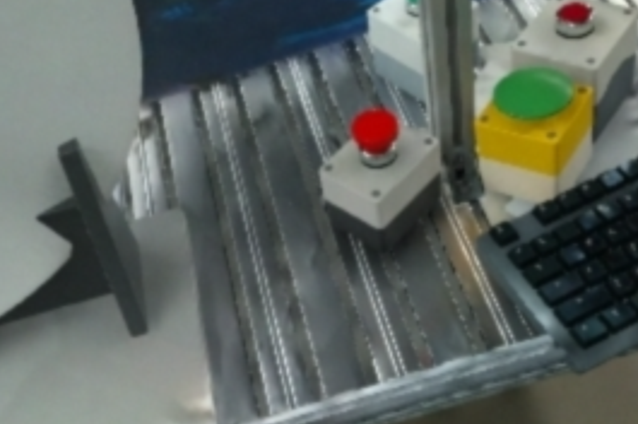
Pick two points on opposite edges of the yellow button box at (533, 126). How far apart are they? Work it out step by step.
Physical span ≈ 10.2 cm
Opposite edges: (533, 68), (533, 202)
Span in pixels = 202 − 68 = 134 px
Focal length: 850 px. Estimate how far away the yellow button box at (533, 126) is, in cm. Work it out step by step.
Depth = focal length × physical span / span in pixels = 850 × 10.2 / 134 = 64.7 cm
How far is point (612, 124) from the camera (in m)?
0.70
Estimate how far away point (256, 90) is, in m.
0.82
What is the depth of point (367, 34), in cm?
85.1
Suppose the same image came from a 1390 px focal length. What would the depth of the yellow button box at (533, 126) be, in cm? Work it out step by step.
Depth = focal length × physical span / span in pixels = 1390 × 10.2 / 134 = 105.8 cm
